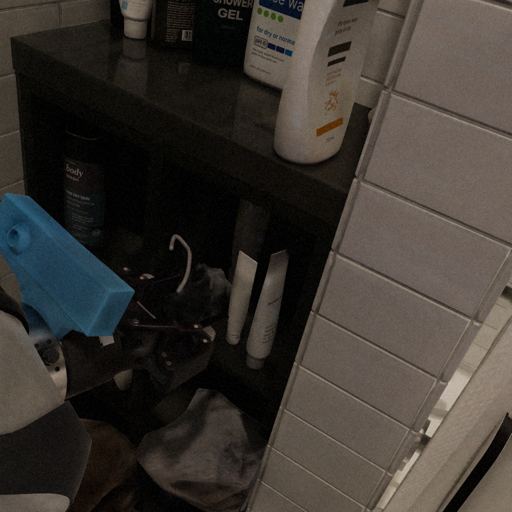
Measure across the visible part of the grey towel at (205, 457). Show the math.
Real size ≈ 14.8 cm
Opposite edges: (177, 496), (241, 411)
Size in pixels = √((241 - 177)² + (496 - 411)²) = 106 px
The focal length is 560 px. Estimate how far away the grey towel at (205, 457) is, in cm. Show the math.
Depth = focal length × real size / size in pixels = 560 × 14.8 / 106 = 78.2 cm
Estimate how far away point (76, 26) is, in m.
0.719
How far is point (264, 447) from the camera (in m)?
0.720
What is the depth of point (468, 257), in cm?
43.5
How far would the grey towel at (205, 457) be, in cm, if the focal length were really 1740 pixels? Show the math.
Depth = focal length × real size / size in pixels = 1740 × 14.8 / 106 = 242.9 cm
